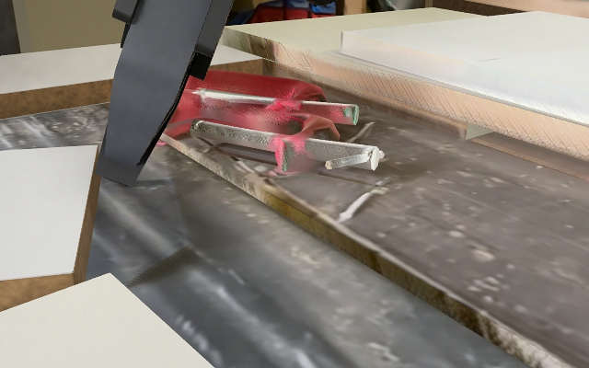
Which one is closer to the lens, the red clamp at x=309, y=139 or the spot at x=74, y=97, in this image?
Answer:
The red clamp at x=309, y=139.
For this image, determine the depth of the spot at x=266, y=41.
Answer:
Around 518 millimeters.
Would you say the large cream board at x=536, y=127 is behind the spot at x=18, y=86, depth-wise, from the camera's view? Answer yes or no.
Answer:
No.
